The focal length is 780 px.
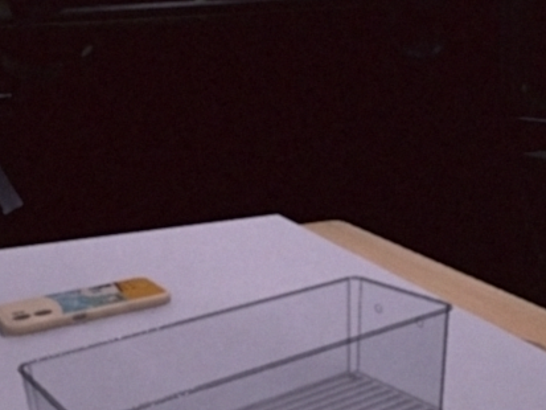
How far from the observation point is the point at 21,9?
0.409m

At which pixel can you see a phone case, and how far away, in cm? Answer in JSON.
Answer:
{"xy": [95, 308], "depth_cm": 73.2}

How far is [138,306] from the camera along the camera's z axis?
0.751 metres

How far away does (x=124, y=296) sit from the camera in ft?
2.503

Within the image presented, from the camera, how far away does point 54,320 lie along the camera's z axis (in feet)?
2.332

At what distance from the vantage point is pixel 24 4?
0.409 metres

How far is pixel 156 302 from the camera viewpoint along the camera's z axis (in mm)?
760

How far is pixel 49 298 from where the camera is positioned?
771 millimetres

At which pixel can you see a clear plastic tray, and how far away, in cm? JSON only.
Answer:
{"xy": [357, 381], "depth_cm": 46.2}

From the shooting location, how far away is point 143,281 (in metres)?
0.815
